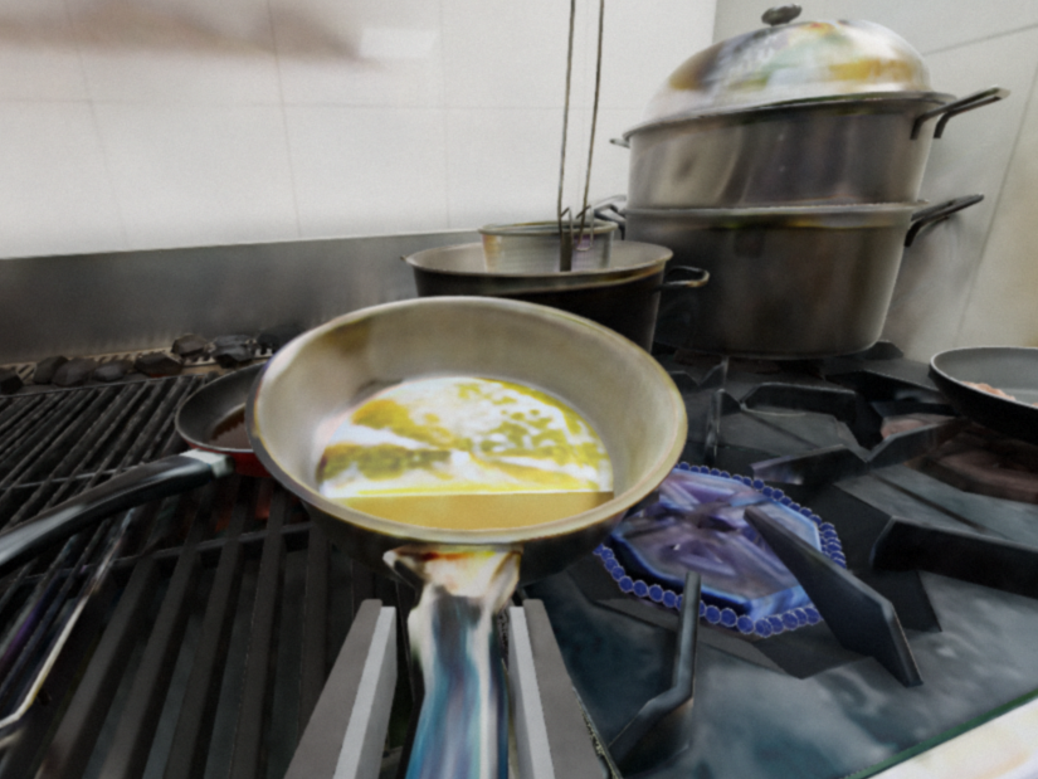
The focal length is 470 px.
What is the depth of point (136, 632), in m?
0.254
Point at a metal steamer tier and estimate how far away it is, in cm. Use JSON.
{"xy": [714, 154], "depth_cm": 50.1}
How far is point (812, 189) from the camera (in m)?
0.471
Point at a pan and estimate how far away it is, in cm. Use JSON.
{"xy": [464, 390], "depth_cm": 30.6}
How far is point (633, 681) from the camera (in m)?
0.221
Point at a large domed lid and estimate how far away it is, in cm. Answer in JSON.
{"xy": [802, 66], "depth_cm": 45.3}
